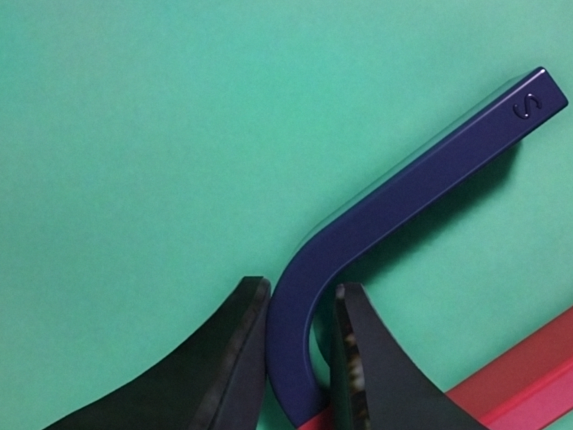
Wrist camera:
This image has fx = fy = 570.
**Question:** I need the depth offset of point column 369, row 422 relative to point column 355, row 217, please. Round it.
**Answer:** -4 cm

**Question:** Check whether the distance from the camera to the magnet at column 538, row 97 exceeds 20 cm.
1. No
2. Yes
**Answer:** 1.

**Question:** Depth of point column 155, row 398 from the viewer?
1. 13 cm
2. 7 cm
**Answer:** 2.

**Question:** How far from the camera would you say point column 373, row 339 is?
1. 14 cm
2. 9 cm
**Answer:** 2.

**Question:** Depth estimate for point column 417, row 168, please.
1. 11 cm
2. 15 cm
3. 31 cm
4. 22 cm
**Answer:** 1.

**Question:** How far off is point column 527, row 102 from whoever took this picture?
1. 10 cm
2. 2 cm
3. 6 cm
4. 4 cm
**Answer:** 1.

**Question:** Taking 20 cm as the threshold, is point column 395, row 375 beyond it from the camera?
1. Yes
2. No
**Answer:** 2.

